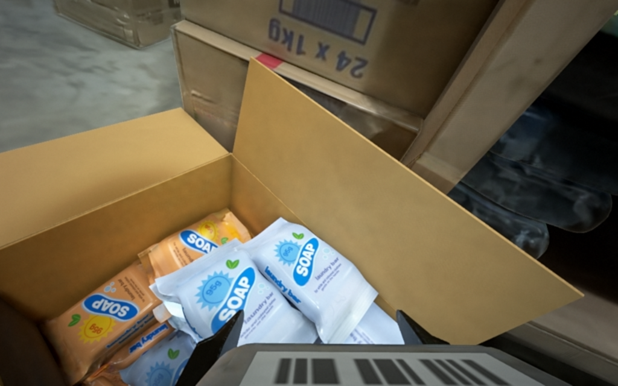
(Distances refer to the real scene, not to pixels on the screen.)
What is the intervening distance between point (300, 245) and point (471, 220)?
0.533 ft

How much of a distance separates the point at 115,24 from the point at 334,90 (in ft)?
3.16

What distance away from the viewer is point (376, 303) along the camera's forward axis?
0.956 ft

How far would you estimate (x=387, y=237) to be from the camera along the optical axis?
0.828ft

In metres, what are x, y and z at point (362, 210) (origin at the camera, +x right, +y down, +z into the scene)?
(0.050, 0.016, 0.260)

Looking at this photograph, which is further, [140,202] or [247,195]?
[247,195]

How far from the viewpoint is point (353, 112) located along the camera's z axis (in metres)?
0.31

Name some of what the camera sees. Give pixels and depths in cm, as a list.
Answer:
- white soap packet (329, 299): 25.7 cm
- orange soap packet (93, 317): 32.2 cm

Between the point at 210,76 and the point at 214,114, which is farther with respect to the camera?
the point at 214,114

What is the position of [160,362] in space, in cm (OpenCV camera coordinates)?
(-18.3, 21.0, 34.2)

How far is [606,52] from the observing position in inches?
9.41

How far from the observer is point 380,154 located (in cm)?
22.9

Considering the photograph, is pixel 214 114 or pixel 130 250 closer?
pixel 130 250

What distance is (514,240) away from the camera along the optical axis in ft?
1.32

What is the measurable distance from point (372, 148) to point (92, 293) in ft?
1.21

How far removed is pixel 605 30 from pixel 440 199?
0.23 m

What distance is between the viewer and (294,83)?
0.31m

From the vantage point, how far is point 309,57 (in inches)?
12.31
